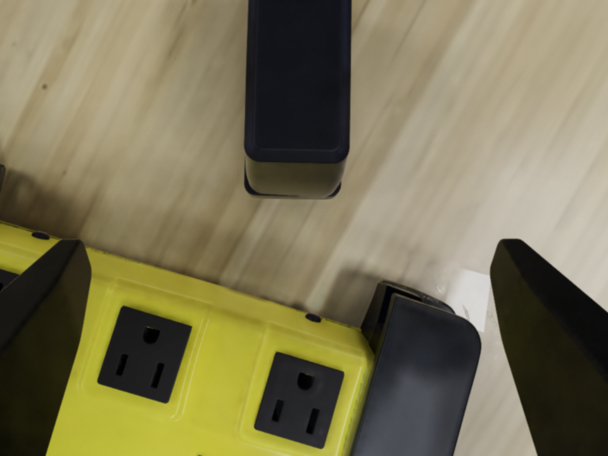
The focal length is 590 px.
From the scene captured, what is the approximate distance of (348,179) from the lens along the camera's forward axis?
24.4 centimetres

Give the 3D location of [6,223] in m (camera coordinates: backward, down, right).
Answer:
(-0.234, -0.002, -0.120)

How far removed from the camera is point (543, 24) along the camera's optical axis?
241mm

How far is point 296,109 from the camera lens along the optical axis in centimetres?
16.6

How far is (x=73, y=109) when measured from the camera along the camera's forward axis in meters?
0.237

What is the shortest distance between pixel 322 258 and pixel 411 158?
0.055 meters

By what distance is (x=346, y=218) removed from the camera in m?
0.246

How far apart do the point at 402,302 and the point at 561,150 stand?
9.7 centimetres

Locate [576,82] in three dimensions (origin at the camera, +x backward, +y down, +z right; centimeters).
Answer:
(-24.3, -5.9, 11.0)

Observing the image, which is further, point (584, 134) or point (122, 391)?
point (584, 134)

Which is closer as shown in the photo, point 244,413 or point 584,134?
point 244,413

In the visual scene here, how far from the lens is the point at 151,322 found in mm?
205

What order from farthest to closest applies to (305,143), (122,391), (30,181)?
(30,181) > (122,391) > (305,143)

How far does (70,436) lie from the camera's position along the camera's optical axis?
0.678 ft

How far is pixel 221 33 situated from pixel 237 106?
0.096ft

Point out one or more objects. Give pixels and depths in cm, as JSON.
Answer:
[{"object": "black power adapter", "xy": [293, 43], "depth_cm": 16.8}]

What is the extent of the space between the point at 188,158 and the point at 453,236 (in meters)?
0.114

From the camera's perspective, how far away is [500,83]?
0.795 feet
